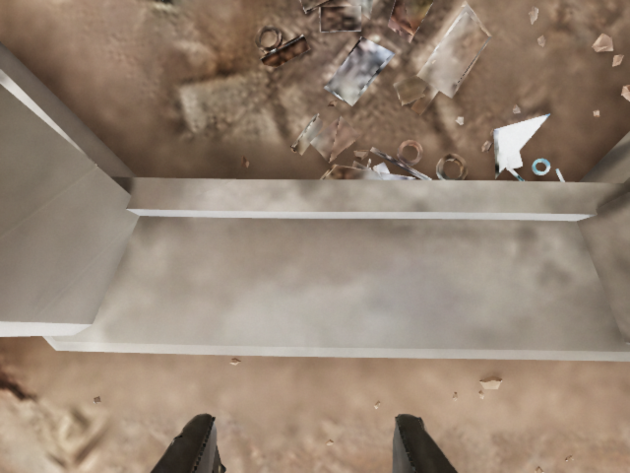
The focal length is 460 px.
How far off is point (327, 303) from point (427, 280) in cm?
3.4

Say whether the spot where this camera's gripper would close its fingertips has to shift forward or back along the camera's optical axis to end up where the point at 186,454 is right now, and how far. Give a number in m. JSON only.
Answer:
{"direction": "back", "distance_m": 0.017}

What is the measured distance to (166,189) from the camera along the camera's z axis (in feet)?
0.463

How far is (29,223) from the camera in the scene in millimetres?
98

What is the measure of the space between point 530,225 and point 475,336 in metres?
0.041

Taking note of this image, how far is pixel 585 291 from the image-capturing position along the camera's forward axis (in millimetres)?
152

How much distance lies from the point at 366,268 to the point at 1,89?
108mm

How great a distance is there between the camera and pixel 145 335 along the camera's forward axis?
0.152 metres

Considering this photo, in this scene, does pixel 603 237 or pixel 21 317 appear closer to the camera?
pixel 21 317

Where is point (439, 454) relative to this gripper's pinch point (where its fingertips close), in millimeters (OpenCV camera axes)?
(24, -4, -16)

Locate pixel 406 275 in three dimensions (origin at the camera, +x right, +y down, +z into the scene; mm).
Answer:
(30, 13, 152)

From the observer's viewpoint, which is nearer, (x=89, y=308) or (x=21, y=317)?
(x=21, y=317)

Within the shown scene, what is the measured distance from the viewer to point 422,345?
0.151 meters

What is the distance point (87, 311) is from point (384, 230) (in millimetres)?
99

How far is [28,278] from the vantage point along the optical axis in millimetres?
106

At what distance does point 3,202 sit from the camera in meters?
0.088

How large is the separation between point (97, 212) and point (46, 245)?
0.020m

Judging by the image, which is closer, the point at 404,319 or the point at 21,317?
the point at 21,317

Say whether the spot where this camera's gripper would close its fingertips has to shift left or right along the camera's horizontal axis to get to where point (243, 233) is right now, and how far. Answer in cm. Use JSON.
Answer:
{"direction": "left", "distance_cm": 2.2}

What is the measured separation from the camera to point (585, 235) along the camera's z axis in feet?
0.495

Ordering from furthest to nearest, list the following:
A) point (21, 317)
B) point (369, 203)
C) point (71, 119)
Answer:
point (71, 119) > point (369, 203) > point (21, 317)

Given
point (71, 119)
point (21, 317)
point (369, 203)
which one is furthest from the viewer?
point (71, 119)

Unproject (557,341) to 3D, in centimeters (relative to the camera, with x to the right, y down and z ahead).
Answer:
(8.0, 3.5, 15.1)

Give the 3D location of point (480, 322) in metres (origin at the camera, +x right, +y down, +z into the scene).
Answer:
(0.055, 0.028, 0.151)

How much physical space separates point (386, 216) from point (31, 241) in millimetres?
98

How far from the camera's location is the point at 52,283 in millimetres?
117

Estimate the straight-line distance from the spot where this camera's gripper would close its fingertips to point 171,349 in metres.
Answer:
0.074
